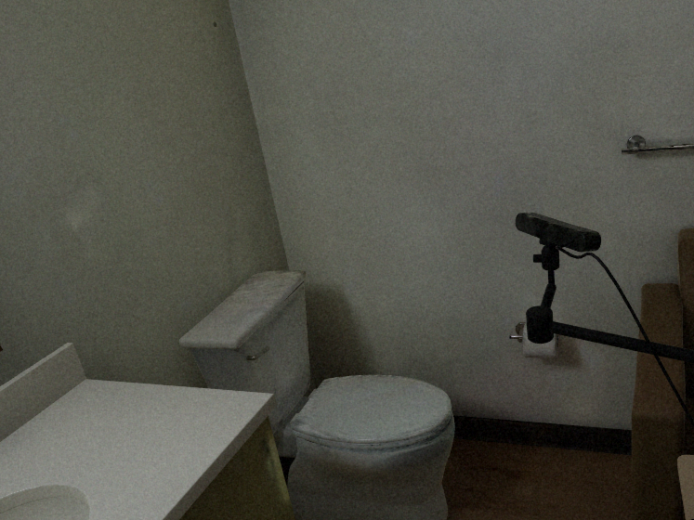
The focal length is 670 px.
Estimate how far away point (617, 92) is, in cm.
189.5
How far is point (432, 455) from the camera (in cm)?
197.8
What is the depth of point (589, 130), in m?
1.964
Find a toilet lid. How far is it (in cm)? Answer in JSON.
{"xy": [357, 410], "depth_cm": 208.9}
